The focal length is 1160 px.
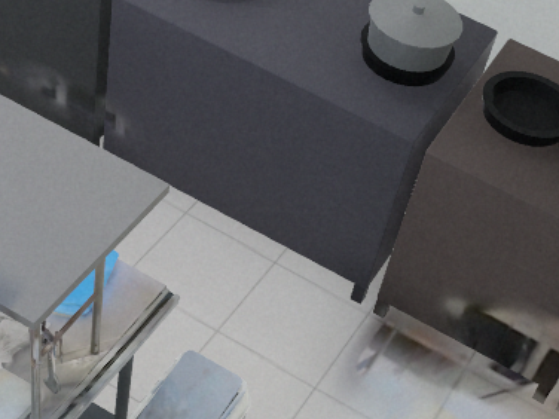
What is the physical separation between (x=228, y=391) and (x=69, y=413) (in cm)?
53.3

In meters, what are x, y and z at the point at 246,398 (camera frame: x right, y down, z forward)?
(-0.093, 0.526, 3.225)

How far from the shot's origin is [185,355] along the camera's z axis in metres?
3.220

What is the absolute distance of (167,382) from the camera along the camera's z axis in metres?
3.176

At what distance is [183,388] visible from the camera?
10.395 ft

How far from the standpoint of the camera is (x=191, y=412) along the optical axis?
3133 mm

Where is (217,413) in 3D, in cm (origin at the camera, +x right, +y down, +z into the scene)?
(-16.6, 55.1, 313.3)

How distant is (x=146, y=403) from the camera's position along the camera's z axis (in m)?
3.135

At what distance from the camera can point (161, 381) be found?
3.182 meters

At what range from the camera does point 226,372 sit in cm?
319.8

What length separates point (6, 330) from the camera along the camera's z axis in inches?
113.29

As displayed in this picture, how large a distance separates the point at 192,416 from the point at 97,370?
370 mm

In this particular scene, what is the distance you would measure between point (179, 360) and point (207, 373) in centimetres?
9.7

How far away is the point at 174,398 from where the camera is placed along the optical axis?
3151mm

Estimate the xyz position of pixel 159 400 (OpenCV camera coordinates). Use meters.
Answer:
(-0.323, 0.516, 3.148)
